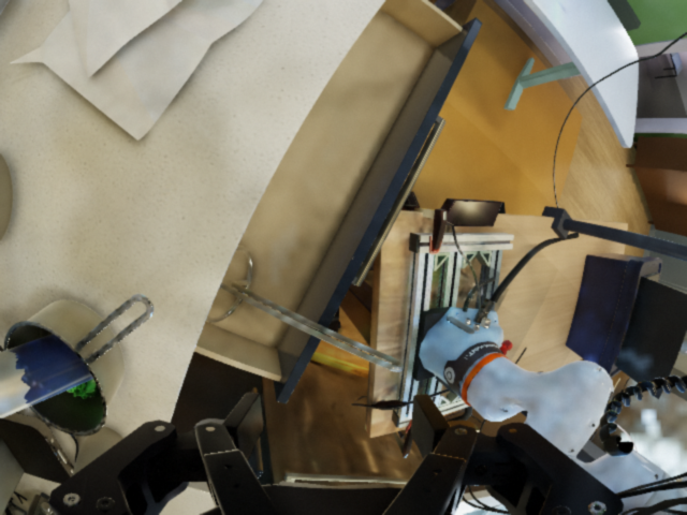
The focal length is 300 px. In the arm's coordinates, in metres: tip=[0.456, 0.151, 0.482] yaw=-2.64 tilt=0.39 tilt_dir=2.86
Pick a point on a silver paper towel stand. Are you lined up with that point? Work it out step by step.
Silver paper towel stand: at (283, 318)
Spot straight below the gripper: (276, 247)
Offset right in the picture ≈ -0.003 m
Offset up in the picture ≈ -0.078 m
Picture right, in the arm's axes = (cos(yaw), sin(yaw)) = (cos(-2.64), sin(-2.64)) = (-0.877, -0.481)
Picture up, in the arm's axes = (-sin(yaw), cos(yaw)) = (0.481, -0.877)
Move = offset right × picture right + offset up × picture up = -0.003 × (-0.877, -0.481) + (-0.078) × (0.481, -0.877) = (-0.035, 0.070) m
Target = tip + move = (0.456, 0.151) + (-0.035, 0.070) = (0.421, 0.221) m
Distance to move = √((-0.035)² + 0.070²) = 0.078 m
Lined up (within 0.02 m)? 0.078 ≥ 0.02, so no
